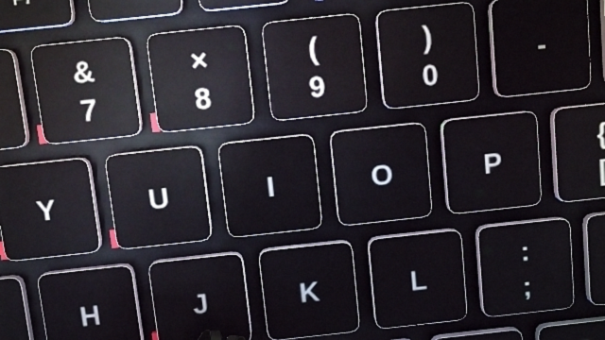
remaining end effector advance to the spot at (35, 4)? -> 3.0 cm
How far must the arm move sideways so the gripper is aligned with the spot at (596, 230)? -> right 6.0 cm
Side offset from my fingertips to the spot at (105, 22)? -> left 1.8 cm
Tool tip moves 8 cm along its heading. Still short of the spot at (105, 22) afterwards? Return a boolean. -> false
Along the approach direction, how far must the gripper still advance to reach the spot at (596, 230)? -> 1.5 cm
